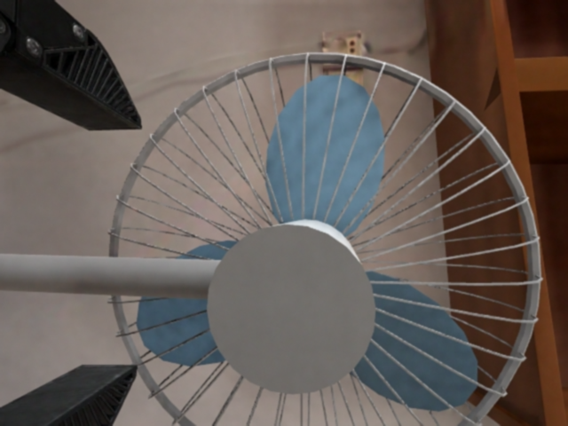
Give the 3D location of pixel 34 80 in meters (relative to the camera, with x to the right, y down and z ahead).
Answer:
(-0.081, -0.043, 0.117)

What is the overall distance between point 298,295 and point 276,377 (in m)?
0.05

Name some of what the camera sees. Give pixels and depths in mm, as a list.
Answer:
- standing fan [402,347]: 338 mm

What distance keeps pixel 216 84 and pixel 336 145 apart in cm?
13.5

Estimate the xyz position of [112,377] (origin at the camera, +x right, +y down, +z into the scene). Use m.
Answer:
(-0.069, 0.067, 0.146)

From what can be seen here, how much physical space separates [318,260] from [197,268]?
0.384ft

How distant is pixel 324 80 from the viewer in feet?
1.12

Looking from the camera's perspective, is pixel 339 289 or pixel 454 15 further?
pixel 454 15

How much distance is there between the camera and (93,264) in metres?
0.29

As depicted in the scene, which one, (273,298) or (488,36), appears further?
(488,36)

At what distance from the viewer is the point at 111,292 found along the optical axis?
0.948ft

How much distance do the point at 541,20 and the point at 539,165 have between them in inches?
11.59

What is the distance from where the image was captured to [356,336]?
0.20m

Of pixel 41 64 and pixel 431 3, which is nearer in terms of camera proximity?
pixel 41 64

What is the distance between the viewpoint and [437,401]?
341mm

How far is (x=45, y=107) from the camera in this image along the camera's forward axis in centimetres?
14.1

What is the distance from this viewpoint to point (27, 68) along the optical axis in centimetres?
10.7

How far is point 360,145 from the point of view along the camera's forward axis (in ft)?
1.16
